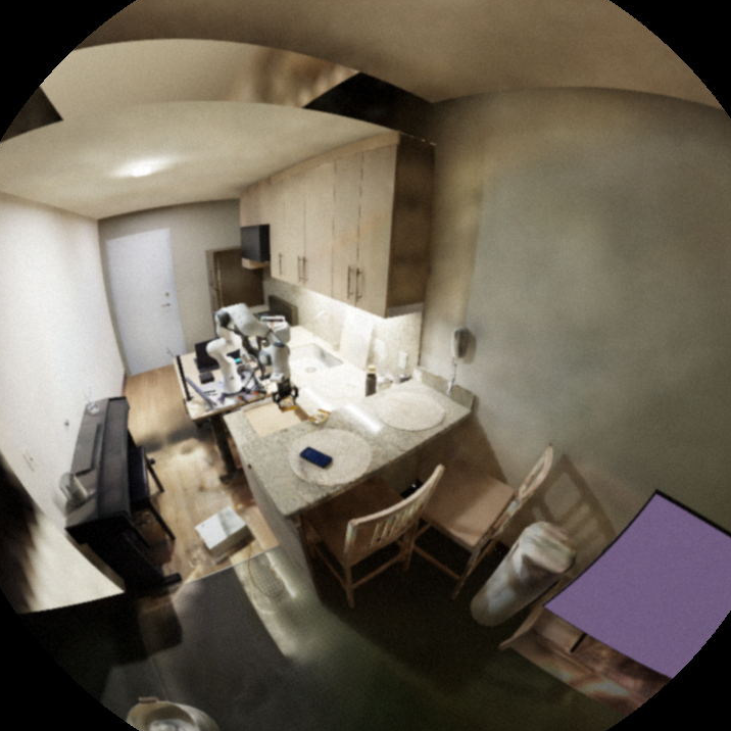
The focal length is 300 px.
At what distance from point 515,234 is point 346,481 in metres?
1.34

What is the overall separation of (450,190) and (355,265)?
699 mm

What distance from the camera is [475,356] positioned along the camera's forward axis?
157.3 centimetres

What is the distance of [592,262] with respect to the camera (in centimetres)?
93.3

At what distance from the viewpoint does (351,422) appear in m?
1.55

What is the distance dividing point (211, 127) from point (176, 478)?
263.7cm

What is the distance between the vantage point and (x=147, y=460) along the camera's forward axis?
6.095ft

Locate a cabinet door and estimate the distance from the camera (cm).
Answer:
(346, 257), 173.6 cm

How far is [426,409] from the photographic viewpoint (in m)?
1.66

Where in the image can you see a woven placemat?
(355, 455)

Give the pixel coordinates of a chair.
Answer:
(465,512)

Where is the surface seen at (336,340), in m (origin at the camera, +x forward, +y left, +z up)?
(2.560, 0.250, 0.215)

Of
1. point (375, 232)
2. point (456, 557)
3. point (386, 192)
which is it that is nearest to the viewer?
point (386, 192)

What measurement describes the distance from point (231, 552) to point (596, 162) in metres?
2.98

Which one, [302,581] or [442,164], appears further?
[302,581]

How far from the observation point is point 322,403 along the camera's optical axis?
1.90 metres

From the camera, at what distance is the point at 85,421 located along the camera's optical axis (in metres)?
1.56

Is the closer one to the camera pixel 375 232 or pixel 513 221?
pixel 513 221

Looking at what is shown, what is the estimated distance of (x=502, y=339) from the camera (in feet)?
4.61

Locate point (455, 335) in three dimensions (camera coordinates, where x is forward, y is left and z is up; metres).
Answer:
(1.550, -0.484, 0.162)
